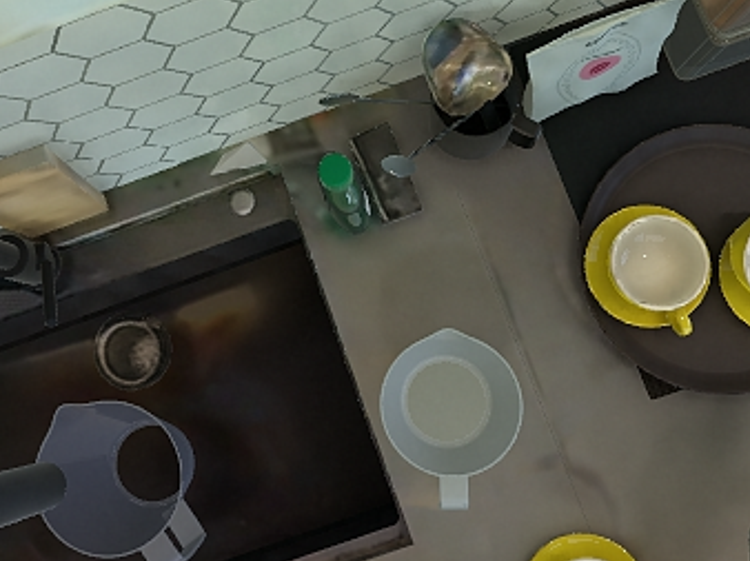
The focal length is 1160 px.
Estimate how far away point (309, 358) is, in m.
1.435
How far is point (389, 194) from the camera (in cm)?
124.9
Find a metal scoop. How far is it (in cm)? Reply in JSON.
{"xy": [451, 69], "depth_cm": 114.9}
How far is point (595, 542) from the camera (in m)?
1.157
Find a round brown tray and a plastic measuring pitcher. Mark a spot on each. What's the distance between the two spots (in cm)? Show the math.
Round brown tray: pixel (748, 180), depth ≈ 120.9 cm
Plastic measuring pitcher: pixel (418, 415), depth ≈ 121.3 cm
Difference across the image ≈ 42.4 cm
Depth difference = 121.3 − 120.9 = 0.4 cm
Distance = √(difference across the image² + depth difference²) = √(42.4² + 0.4²) = 42.4 cm
